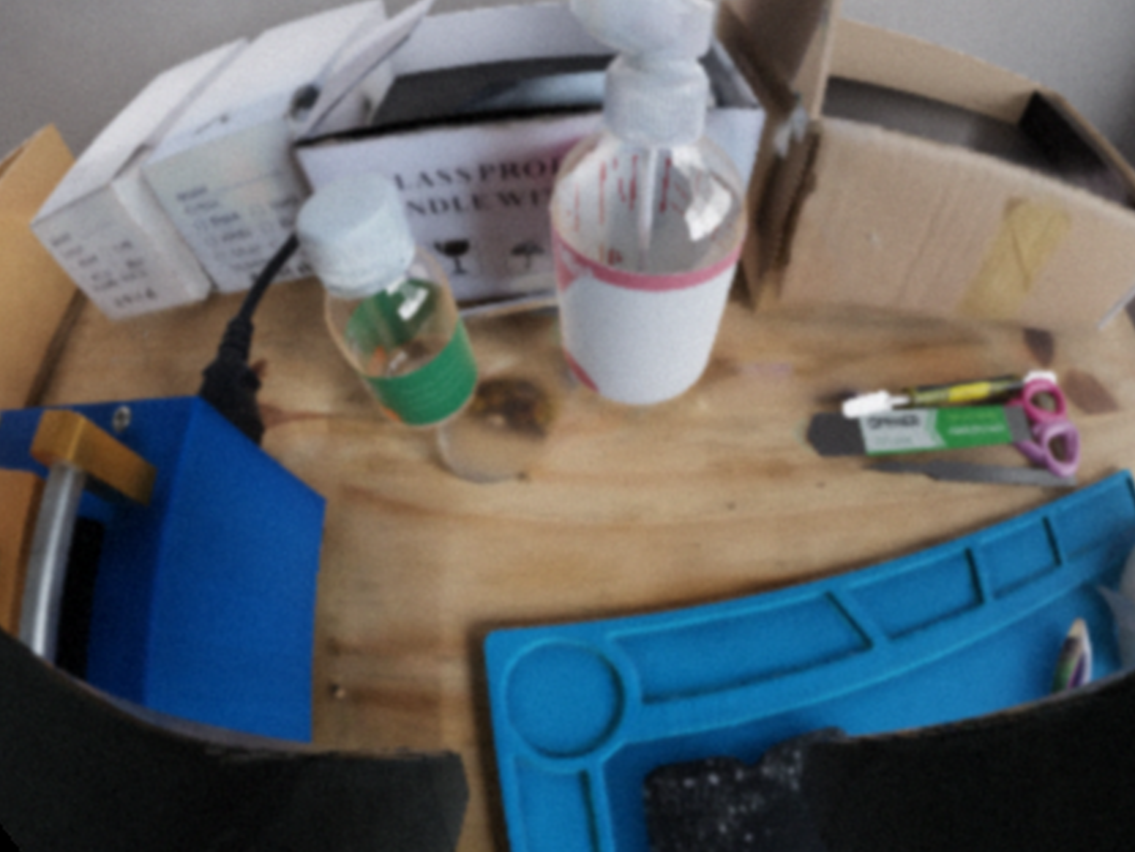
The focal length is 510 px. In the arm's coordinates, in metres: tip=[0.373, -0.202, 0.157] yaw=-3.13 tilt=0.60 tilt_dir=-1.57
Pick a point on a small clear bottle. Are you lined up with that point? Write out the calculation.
Small clear bottle: at (426, 337)
Spot straight below the gripper: (618, 706)
Error right in the image ~ -0.062 m
Error up in the image ~ 0.110 m
Image right, in the arm's axes = (cos(yaw), sin(yaw)) = (cos(-3.13), sin(-3.13)) = (-1.000, -0.012)
Image up, in the arm's axes = (-sin(yaw), cos(yaw)) = (0.012, -1.000)
Move = error right * image right + error up * image up = -0.062 * (-1.000, -0.012) + 0.110 * (0.012, -1.000) = (0.063, -0.109) m
Target = tip + move = (0.373, -0.202) + (0.063, -0.109) = (0.436, -0.311) m
Distance to move = sqrt(0.063**2 + (-0.109)**2) = 0.126 m
Lined up (within 0.02 m)? 0.126 >= 0.02, so no
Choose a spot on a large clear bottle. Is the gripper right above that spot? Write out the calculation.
Large clear bottle: at (626, 266)
Spot straight below the gripper: (618, 706)
Error right in the image ~ 0.000 m
Error up in the image ~ 0.114 m
Image right, in the arm's axes = (cos(yaw), sin(yaw)) = (cos(-3.13), sin(-3.13)) = (-1.000, -0.012)
Image up, in the arm's axes = (-sin(yaw), cos(yaw)) = (0.012, -1.000)
Move = error right * image right + error up * image up = 0.000 * (-1.000, -0.012) + 0.114 * (0.012, -1.000) = (0.001, -0.114) m
Target = tip + move = (0.373, -0.202) + (0.001, -0.114) = (0.374, -0.316) m
Distance to move = sqrt(0.001**2 + (-0.114)**2) = 0.114 m
Lined up (within 0.02 m)? 0.114 >= 0.02, so no
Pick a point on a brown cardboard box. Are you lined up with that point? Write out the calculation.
Brown cardboard box: at (825, 189)
Spot straight below the gripper: (618, 706)
Error right in the image ~ 0.079 m
Error up in the image ~ 0.171 m
Image right, in the arm's axes = (cos(yaw), sin(yaw)) = (cos(-3.13), sin(-3.13)) = (-1.000, -0.012)
Image up, in the arm's axes = (-sin(yaw), cos(yaw)) = (0.012, -1.000)
Move = error right * image right + error up * image up = 0.079 * (-1.000, -0.012) + 0.171 * (0.012, -1.000) = (-0.077, -0.172) m
Target = tip + move = (0.373, -0.202) + (-0.077, -0.172) = (0.296, -0.374) m
Distance to move = sqrt((-0.077)**2 + (-0.172)**2) = 0.188 m
Lined up (within 0.02 m)? 0.188 >= 0.02, so no
